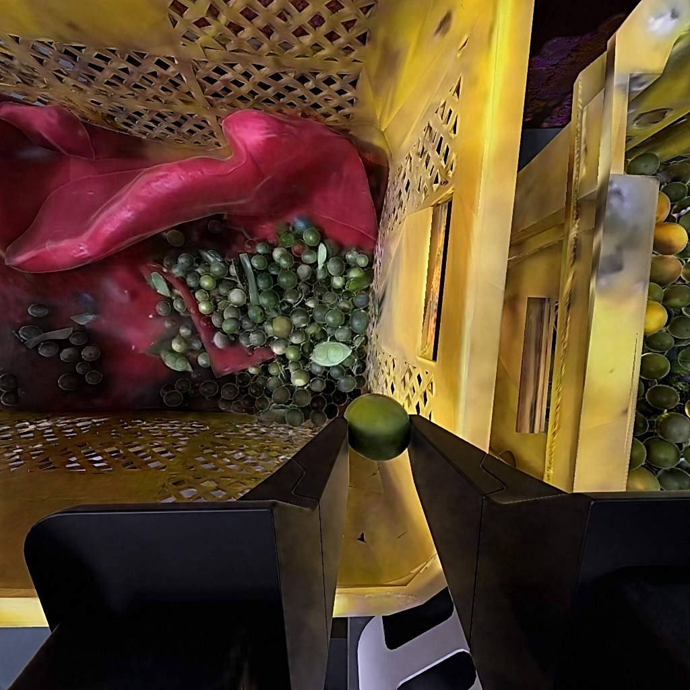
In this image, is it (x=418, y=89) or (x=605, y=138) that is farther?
(x=418, y=89)

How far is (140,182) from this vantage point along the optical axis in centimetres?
25.2

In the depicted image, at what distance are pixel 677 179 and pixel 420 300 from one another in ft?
0.793

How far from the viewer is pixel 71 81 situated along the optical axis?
268mm

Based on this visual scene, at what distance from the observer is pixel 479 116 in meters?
0.162

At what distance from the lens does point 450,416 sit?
17.6 centimetres

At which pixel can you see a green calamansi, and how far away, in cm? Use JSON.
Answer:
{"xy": [383, 438], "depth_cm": 9.5}

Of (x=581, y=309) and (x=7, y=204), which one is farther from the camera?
(x=7, y=204)

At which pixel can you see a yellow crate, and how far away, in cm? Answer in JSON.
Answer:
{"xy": [410, 38], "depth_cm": 21.5}

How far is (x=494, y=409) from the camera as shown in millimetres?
301

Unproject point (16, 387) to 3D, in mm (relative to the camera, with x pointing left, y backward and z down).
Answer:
(407, -400, 53)

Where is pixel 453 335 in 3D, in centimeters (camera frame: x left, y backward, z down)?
(-5.9, -17.7, -0.5)

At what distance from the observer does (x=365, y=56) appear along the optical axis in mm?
235

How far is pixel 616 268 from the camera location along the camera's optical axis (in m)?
0.153

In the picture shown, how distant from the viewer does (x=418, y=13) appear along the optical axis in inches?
7.76

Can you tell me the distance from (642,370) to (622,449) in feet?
0.416

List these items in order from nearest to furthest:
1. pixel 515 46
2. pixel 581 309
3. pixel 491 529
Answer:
pixel 491 529, pixel 515 46, pixel 581 309

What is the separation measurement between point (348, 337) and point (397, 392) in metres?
0.126

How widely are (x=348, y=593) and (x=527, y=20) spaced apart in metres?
0.290
